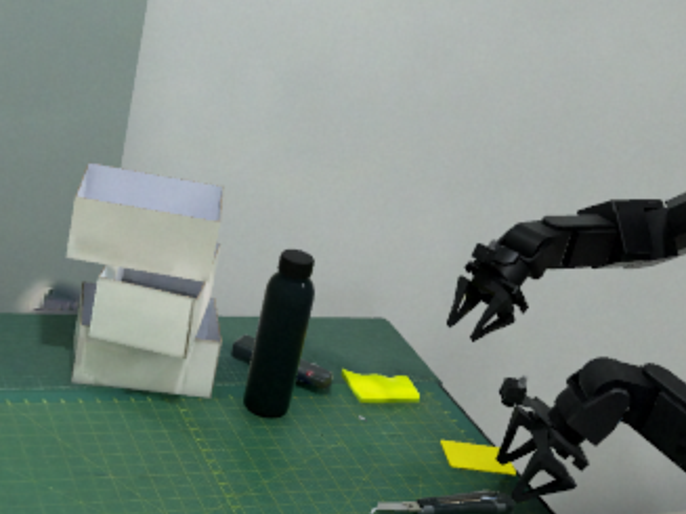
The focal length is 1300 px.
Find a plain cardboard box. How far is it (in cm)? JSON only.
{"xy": [108, 229], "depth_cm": 179.9}
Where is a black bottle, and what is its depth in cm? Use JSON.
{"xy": [271, 353], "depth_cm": 182.9}
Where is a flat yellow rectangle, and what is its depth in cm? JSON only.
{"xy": [456, 452], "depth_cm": 187.1}
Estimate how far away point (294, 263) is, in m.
1.793
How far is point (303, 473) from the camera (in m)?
1.755
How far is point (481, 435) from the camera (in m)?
1.936
